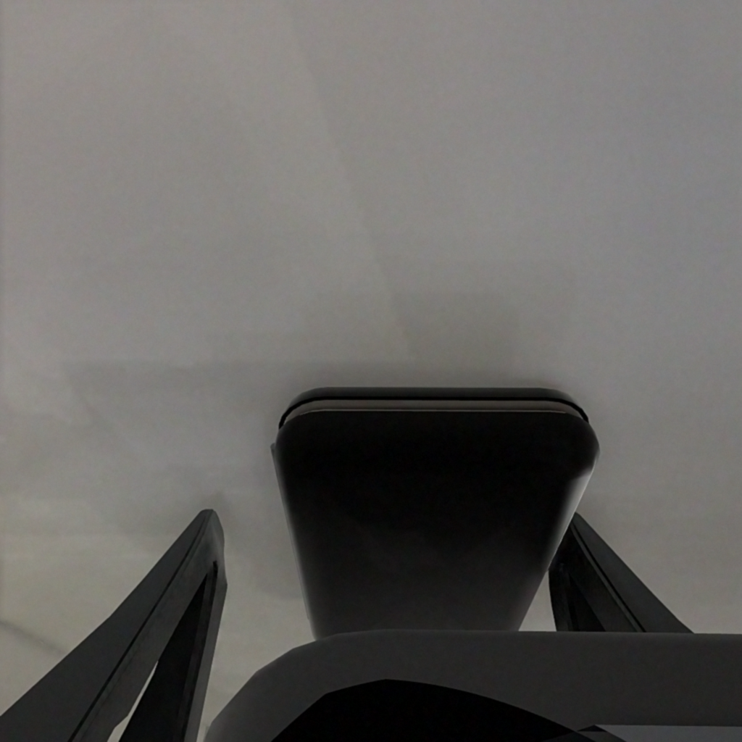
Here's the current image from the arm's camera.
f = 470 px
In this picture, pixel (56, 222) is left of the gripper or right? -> Left.
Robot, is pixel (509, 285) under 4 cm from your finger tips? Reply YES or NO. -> NO
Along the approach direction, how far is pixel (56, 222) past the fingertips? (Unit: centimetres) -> Estimated 1.0 cm.
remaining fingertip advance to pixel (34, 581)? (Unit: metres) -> Roughly 0.011 m ahead of the tips.
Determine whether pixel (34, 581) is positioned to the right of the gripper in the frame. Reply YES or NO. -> NO
